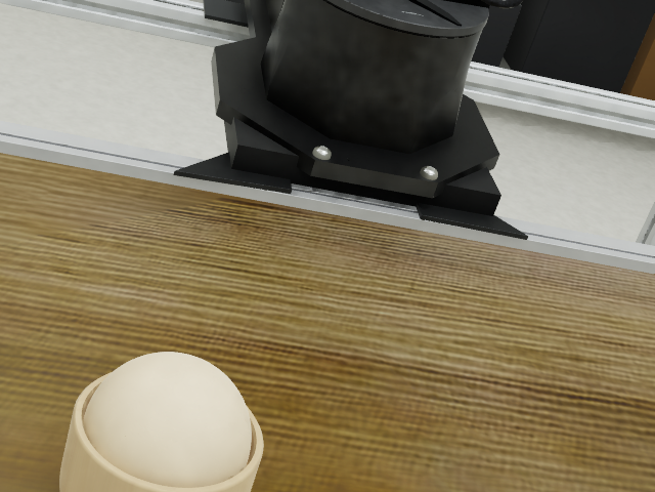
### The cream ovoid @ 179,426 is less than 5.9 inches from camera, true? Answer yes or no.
No.

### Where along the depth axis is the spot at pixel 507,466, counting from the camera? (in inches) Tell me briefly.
About 16.4 inches.

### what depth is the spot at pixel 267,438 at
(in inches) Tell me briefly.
I'd estimate 15.5 inches.

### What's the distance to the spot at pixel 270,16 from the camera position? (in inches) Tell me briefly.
It's about 27.6 inches away.

